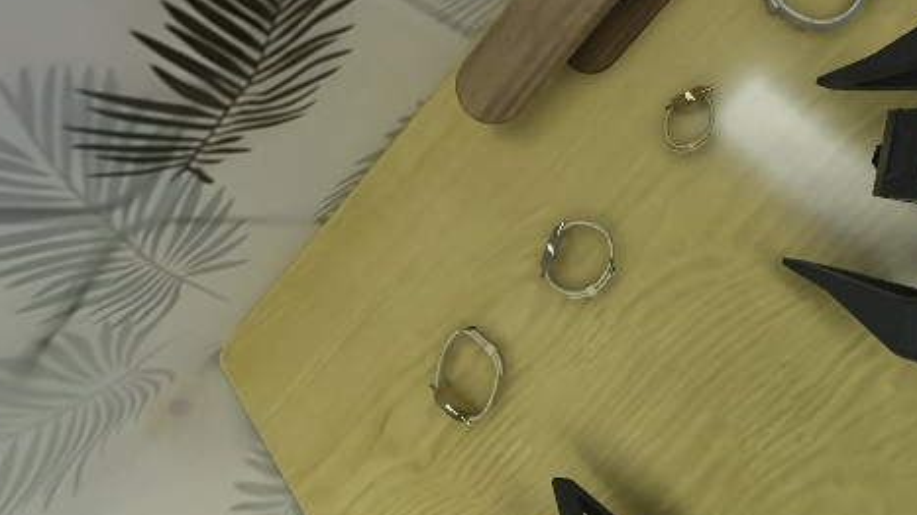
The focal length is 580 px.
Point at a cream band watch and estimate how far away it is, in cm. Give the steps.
Position in the image: (454, 409)
Edges: (455, 418), (483, 334)
Apparent size = √((483 - 455)² + (418 - 334)²) = 89 px
Actual size ≈ 6.1 cm
Depth = focal length · actual size / apparent size = 580 · 6.1 / 89 = 39.8 cm
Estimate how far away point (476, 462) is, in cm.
43.3
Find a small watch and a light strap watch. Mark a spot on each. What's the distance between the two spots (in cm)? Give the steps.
Small watch: pixel (684, 103), depth ≈ 36.2 cm
Light strap watch: pixel (558, 230), depth ≈ 38.8 cm
Gap in the image plane ≈ 11.1 cm
Depth gap = 38.8 - 36.2 = 2.6 cm
Distance = √(gap in the image plane² + depth gap²) = √(11.1² + 2.6²) = 11.4 cm
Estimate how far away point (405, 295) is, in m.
0.472
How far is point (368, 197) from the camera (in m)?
0.496
